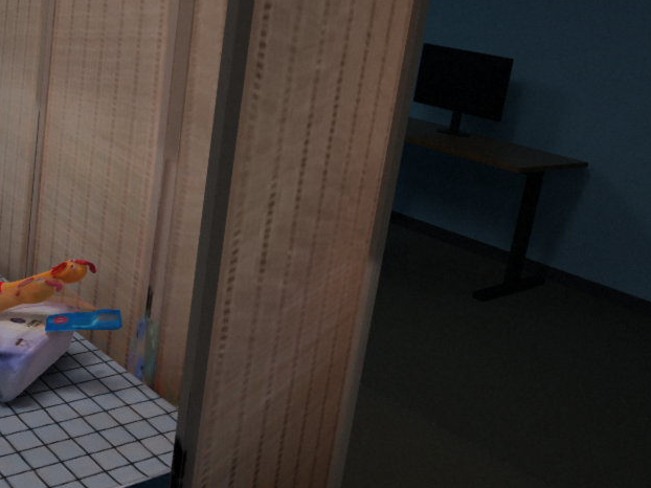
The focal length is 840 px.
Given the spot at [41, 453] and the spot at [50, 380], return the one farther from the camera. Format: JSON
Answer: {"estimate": "spot at [50, 380]"}
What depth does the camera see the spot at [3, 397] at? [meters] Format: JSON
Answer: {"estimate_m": 1.19}
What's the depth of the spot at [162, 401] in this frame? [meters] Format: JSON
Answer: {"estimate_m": 1.28}
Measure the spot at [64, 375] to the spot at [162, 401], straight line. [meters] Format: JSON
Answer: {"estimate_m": 0.17}
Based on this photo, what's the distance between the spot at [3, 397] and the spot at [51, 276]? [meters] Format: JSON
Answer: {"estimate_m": 0.22}
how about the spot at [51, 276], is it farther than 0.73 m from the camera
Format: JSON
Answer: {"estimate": true}
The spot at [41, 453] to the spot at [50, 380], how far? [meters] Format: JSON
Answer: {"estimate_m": 0.21}
